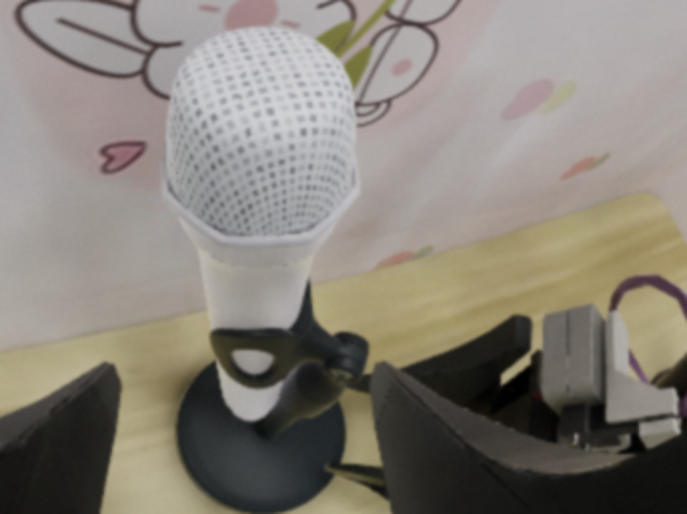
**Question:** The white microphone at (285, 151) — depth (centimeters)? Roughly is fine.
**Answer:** 11 cm

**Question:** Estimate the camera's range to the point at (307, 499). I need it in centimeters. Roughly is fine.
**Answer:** 34 cm

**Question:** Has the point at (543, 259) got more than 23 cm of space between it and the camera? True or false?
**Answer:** true

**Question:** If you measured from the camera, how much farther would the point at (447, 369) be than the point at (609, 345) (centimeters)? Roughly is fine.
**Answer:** 9 cm

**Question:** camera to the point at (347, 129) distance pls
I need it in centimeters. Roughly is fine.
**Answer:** 12 cm

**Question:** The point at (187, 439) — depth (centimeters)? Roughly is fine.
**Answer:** 33 cm

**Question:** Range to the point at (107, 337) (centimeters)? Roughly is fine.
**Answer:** 36 cm

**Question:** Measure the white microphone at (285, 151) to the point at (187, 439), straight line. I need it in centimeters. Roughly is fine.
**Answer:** 27 cm

